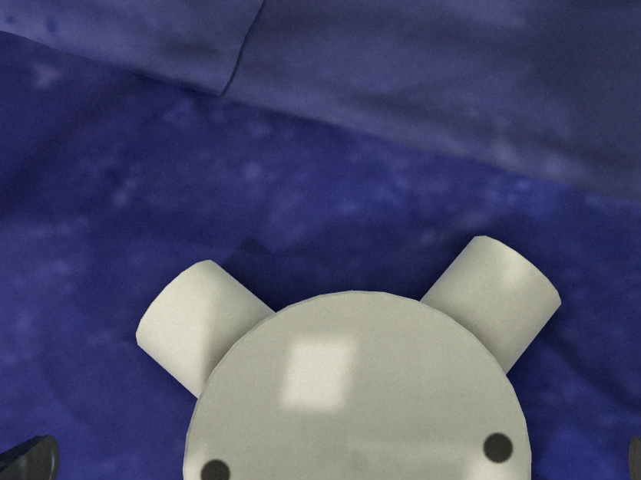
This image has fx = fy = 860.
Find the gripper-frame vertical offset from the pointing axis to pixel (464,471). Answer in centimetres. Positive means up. -1.9
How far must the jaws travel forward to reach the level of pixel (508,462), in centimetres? 2.0
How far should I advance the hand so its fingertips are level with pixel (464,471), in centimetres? 2.0
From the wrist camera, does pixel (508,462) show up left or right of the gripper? right
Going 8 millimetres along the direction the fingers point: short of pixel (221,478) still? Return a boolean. true
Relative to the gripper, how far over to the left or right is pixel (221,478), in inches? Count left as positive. +1.0
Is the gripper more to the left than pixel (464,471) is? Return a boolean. true
